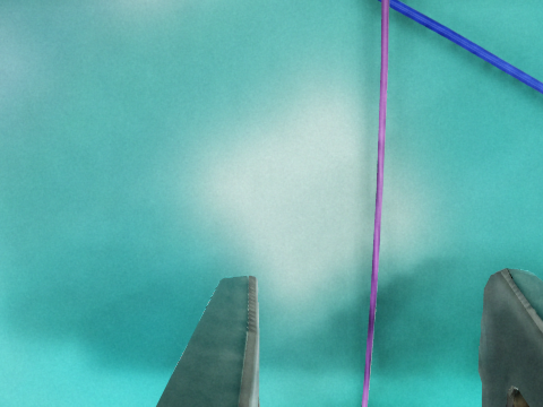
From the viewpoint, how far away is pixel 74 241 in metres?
0.110

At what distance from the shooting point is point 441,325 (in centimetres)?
11.6

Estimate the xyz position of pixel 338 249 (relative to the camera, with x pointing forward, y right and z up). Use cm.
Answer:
(11.0, 1.0, -0.7)

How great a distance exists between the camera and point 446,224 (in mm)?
109

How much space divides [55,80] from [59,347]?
0.044 meters

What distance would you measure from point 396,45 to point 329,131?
1.5 cm

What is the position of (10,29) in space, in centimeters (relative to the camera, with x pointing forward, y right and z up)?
(9.7, -3.5, 2.3)

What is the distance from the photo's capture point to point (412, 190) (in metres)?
0.106

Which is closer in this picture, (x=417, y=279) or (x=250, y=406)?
(x=250, y=406)

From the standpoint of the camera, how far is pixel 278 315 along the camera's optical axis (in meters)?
0.115

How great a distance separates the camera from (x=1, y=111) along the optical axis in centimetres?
10.2

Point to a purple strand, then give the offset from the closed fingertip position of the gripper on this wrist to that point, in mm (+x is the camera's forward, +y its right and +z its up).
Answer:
(377,222), offset (5, 2, 11)

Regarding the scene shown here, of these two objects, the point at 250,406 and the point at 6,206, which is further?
the point at 6,206

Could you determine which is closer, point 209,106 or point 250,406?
point 250,406

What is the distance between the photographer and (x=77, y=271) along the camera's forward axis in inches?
4.41

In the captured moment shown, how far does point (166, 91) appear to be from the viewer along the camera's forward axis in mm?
101

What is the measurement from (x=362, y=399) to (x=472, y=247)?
30 mm
